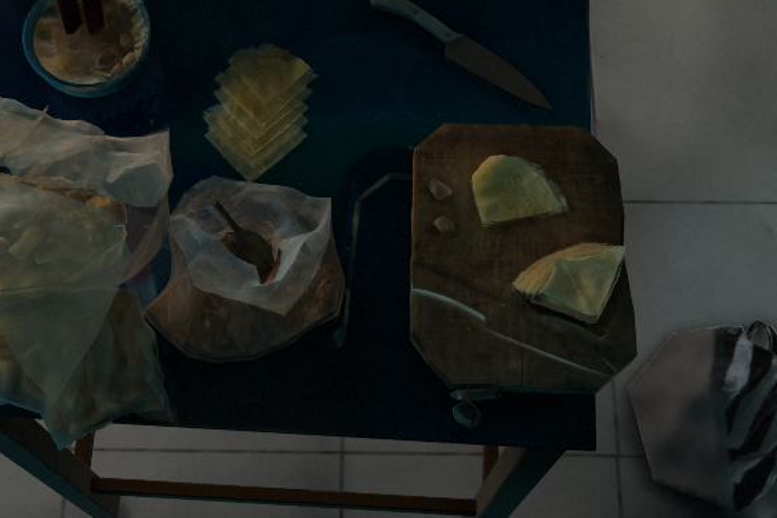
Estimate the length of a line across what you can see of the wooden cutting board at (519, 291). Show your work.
Actual size ~ 24.4 cm
Opposite edges: (507, 124), (527, 392)
Size in pixels = sqrt((527 - 507)**2 + (392 - 124)**2) = 269 px
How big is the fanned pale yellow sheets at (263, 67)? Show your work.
Actual size ~ 5.4 cm
Opposite edges: (245, 84), (285, 48)
Size in pixels = sqrt((285 - 245)**2 + (84 - 48)**2) = 54 px
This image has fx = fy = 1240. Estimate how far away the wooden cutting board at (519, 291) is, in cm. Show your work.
Depth = focal length * actual size / size in pixels = 1240 * 24.4 / 269 = 112.5 cm
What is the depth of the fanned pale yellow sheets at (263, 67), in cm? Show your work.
Depth = focal length * actual size / size in pixels = 1240 * 5.4 / 54 = 124.0 cm
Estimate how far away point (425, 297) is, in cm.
105.2
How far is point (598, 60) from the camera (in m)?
2.05
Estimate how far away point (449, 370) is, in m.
1.03
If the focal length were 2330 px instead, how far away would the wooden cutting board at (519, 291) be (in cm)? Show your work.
Depth = focal length * actual size / size in pixels = 2330 * 24.4 / 269 = 211.3 cm
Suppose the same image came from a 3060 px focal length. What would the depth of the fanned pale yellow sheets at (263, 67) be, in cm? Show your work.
Depth = focal length * actual size / size in pixels = 3060 * 5.4 / 54 = 306.0 cm
